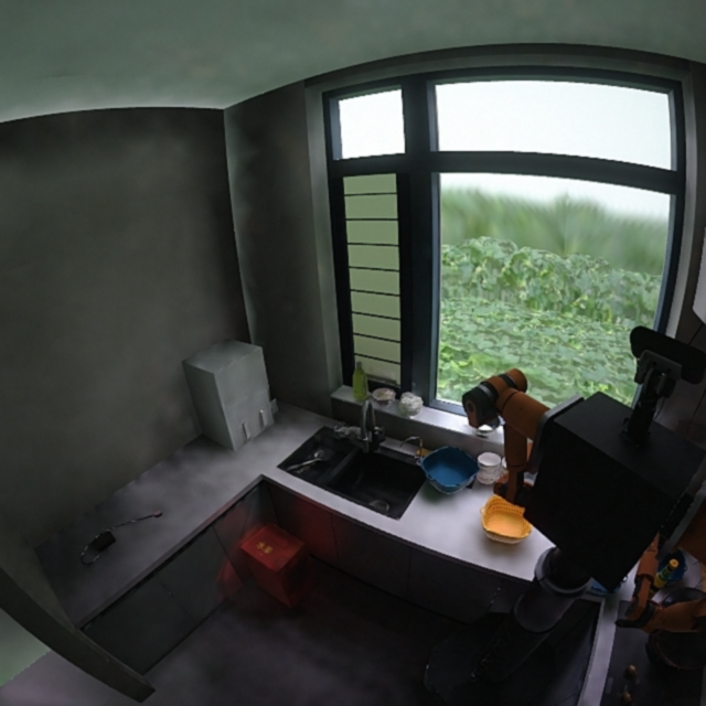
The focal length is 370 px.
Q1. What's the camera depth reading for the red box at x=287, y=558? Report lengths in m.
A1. 1.61 m

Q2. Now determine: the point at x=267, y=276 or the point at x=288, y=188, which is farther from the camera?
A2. the point at x=267, y=276

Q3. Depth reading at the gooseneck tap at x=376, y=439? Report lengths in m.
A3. 1.93 m

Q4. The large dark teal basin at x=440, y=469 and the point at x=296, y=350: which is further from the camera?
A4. the point at x=296, y=350

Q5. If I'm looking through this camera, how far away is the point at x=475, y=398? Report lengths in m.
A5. 0.80 m

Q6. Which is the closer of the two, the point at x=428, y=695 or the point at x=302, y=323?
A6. the point at x=428, y=695

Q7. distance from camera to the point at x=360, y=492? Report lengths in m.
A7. 1.97 m

